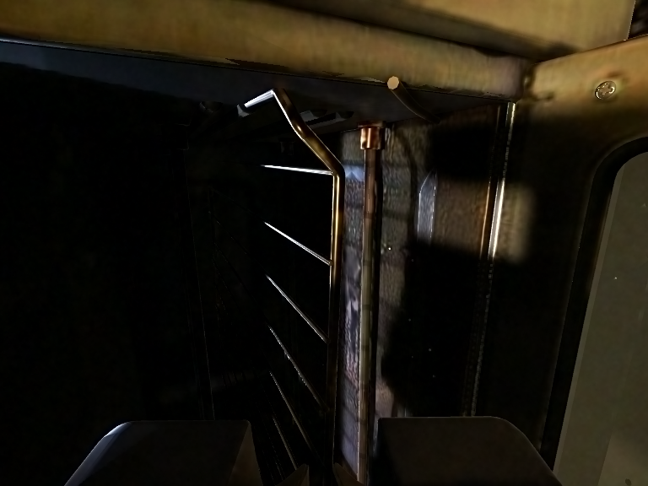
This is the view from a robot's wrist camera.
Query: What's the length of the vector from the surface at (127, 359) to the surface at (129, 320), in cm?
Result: 5.0cm.
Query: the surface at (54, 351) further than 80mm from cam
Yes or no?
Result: Yes.
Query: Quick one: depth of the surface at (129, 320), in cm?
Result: 32.1cm.
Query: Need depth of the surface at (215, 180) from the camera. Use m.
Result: 0.331m.
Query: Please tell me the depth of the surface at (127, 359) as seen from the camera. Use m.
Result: 0.285m.
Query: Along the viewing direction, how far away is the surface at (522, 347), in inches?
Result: 4.8in.
